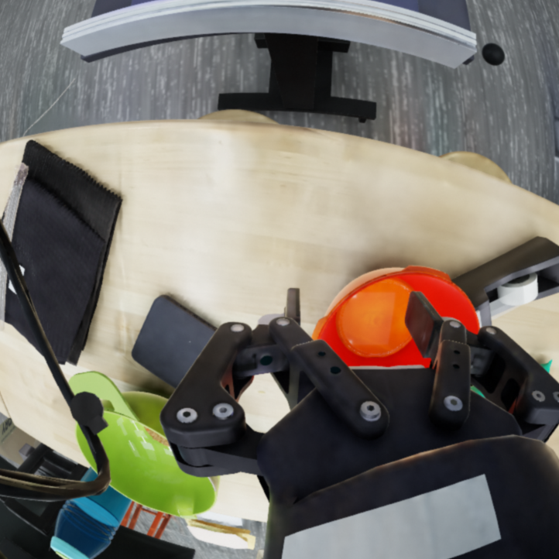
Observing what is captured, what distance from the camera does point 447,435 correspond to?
0.064 meters

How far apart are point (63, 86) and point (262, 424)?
1.904m

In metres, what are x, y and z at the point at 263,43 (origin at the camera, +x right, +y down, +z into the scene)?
(-0.060, -0.911, 0.871)

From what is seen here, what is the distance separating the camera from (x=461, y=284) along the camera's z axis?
24.2 cm

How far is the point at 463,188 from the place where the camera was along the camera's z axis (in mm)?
236

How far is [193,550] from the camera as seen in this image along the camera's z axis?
80.0 cm

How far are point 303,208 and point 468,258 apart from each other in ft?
0.579

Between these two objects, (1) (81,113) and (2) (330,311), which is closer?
(2) (330,311)

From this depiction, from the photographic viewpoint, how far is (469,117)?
3.307 ft

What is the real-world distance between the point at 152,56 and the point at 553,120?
2.136 meters

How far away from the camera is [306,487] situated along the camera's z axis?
54 mm

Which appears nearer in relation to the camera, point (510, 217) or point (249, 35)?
point (510, 217)

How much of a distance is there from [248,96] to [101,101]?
82.1 cm

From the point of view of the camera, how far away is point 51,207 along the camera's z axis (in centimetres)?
24.5

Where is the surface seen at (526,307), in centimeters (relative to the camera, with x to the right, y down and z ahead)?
(29.4, 3.3, 26.0)

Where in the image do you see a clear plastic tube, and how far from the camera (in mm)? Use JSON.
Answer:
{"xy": [22, 169], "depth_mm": 223}

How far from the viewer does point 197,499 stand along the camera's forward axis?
295 millimetres

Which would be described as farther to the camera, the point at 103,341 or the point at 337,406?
the point at 103,341

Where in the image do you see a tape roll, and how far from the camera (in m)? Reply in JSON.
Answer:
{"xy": [503, 305], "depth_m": 0.205}
